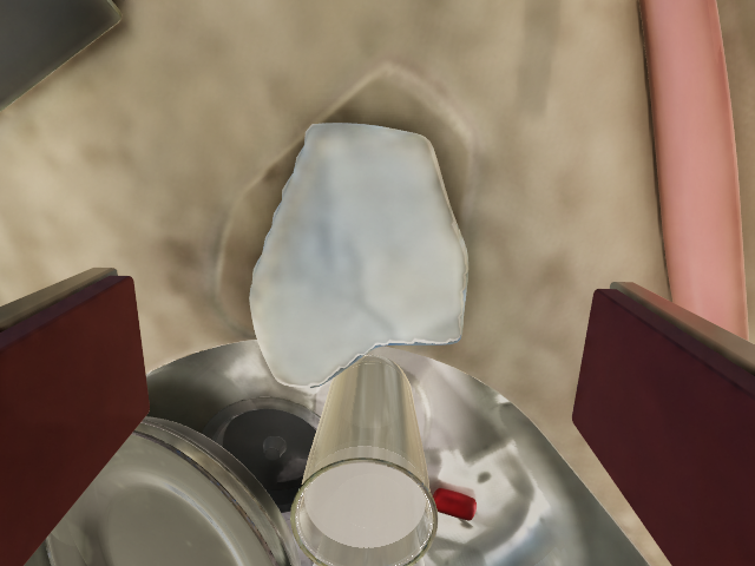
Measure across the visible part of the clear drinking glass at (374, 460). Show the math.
True size ≈ 5.8 cm
Edge pixels: (308, 460), (425, 460)
Size in the image = 425 - 308 = 117 px
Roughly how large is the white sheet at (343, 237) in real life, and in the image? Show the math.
True size ≈ 5.7 cm
Edge pixels: (309, 128), (378, 347)
Size in the image = √((378 - 309)² + (347 - 128)²) = 230 px
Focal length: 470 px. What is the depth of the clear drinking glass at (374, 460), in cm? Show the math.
Distance from the camera = focal length × true size / size in the image = 470 × 5.8 / 117 = 23.3 cm
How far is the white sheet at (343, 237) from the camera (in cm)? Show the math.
Distance from the camera = focal length × true size / size in the image = 470 × 5.7 / 230 = 11.6 cm
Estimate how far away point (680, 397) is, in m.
0.051
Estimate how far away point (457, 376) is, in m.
0.330
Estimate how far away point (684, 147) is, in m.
0.103
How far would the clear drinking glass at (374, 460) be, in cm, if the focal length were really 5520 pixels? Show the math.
Distance from the camera = focal length × true size / size in the image = 5520 × 5.8 / 117 = 273.6 cm
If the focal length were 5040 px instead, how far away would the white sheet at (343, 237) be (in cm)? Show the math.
Distance from the camera = focal length × true size / size in the image = 5040 × 5.7 / 230 = 124.9 cm
